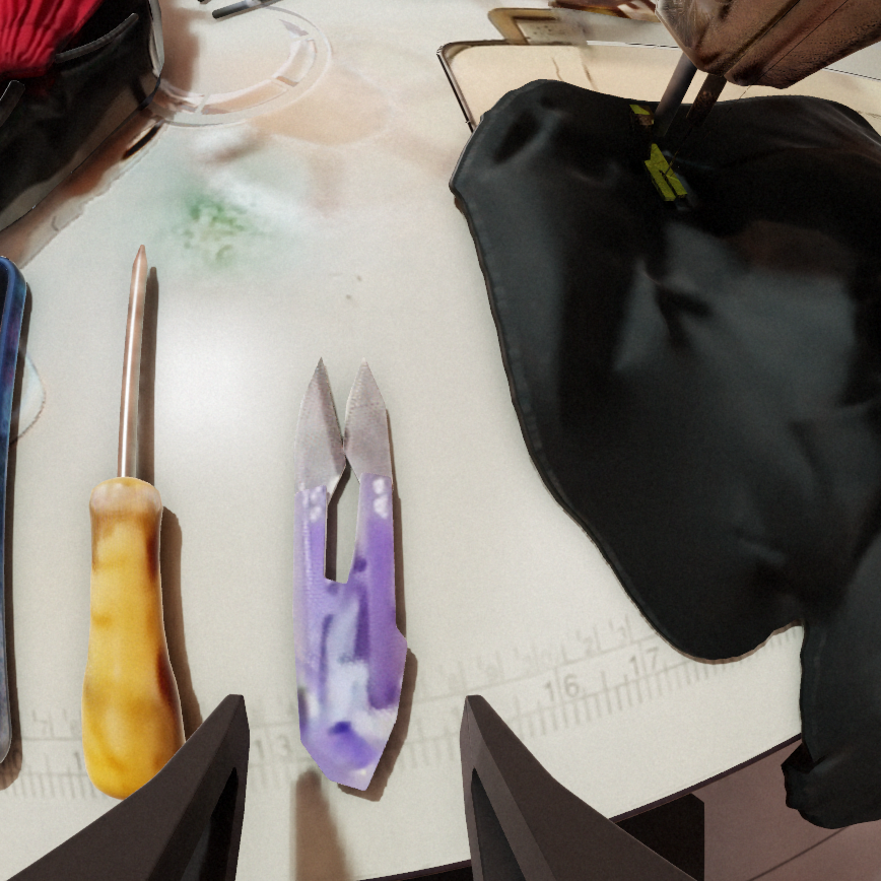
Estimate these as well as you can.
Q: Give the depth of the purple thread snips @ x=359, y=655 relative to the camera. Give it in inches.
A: 5.4
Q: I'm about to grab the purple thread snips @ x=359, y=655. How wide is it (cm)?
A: 2.5
